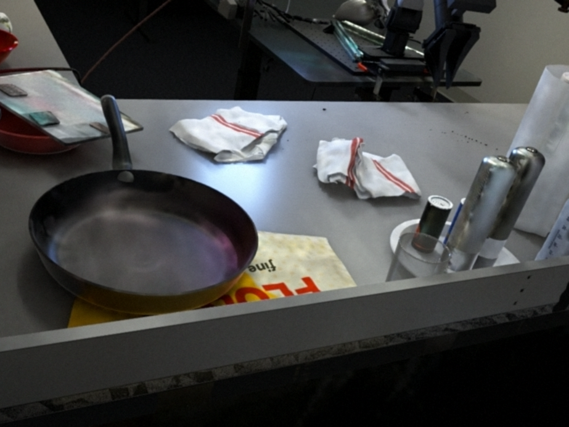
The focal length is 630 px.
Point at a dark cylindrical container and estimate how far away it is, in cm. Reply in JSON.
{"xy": [429, 221], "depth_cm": 101.9}
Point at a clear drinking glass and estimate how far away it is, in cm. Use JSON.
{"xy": [418, 250], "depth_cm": 88.1}
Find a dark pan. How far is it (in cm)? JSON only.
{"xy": [98, 250], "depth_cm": 88.5}
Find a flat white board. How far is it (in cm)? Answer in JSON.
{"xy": [57, 116], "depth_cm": 109.8}
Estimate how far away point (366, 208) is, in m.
1.148
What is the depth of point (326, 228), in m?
1.063
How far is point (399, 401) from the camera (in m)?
1.257
